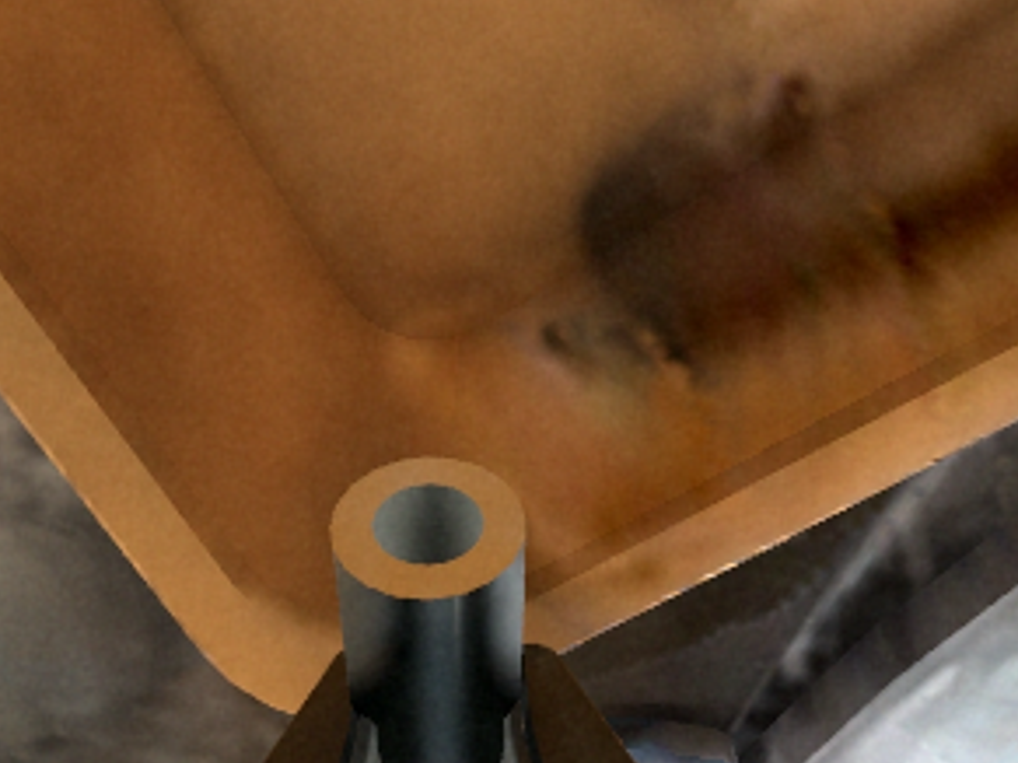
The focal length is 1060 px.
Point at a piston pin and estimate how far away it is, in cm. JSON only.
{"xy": [425, 614], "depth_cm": 7.1}
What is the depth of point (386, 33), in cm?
14.2
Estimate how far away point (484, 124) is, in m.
0.15
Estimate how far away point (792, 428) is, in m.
0.12
